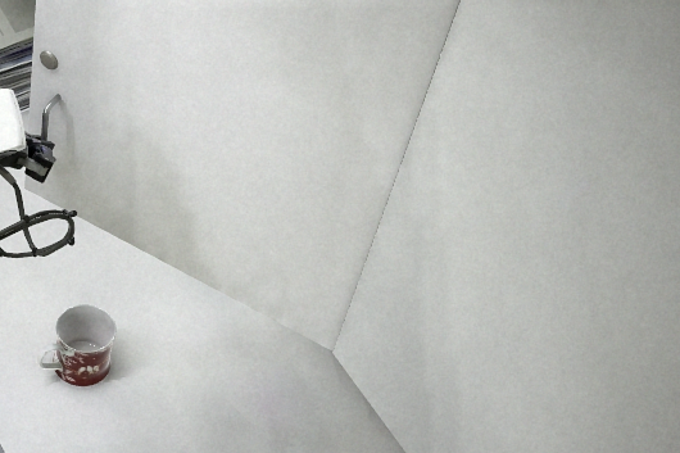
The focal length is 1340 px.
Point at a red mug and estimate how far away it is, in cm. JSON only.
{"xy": [80, 334], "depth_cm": 213.5}
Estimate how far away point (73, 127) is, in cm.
157.9
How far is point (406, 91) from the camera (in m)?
1.301
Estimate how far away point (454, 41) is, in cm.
122.8
